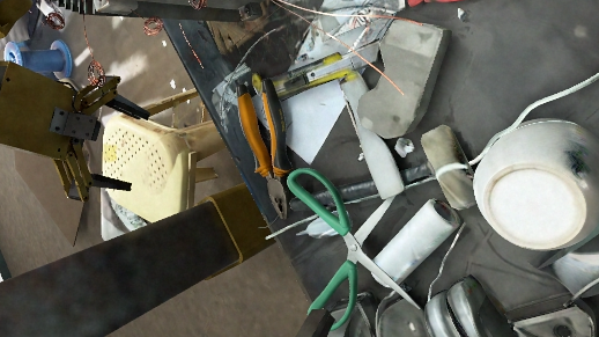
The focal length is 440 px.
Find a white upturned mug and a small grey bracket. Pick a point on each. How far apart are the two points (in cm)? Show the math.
White upturned mug: at (526, 188), depth ≈ 32.9 cm
Small grey bracket: at (539, 328), depth ≈ 42.3 cm
Offset across the image ≈ 15.8 cm
Depth offset = 42.3 − 32.9 = 9.4 cm
Straight-line distance = √(offset across the image² + depth offset²) = √(15.8² + 9.4²) = 18.4 cm
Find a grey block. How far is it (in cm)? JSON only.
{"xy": [415, 73], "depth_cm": 43.9}
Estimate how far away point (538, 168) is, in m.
0.321
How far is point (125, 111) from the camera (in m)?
0.615
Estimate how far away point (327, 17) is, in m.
0.521
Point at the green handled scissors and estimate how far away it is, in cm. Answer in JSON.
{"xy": [352, 240], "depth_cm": 51.9}
